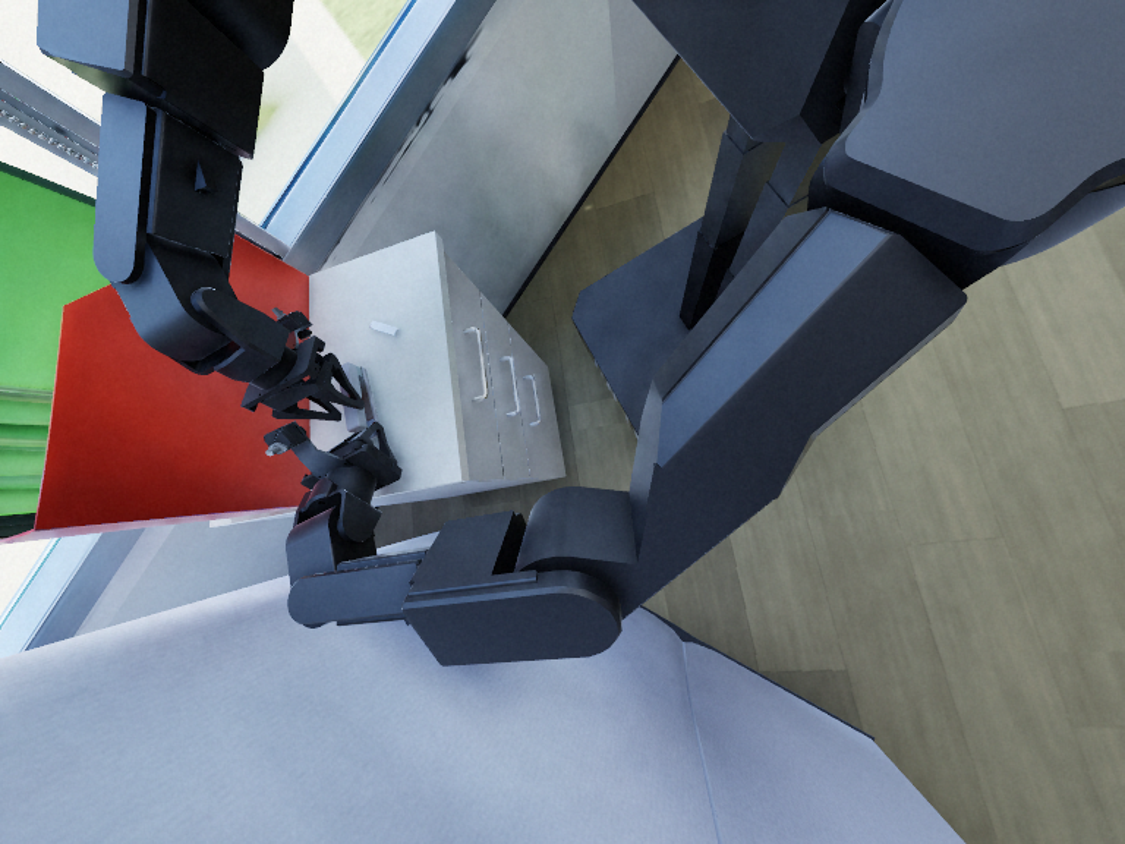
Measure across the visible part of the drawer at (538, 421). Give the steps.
Real size ≈ 39.8 cm
Edge pixels: (529, 346), (546, 477)
Size in the image = √((546 - 529)² + (477 - 346)²) = 132 px
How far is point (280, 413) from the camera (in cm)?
41.3
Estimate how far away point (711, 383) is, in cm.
18.9
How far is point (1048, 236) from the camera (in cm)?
15.2
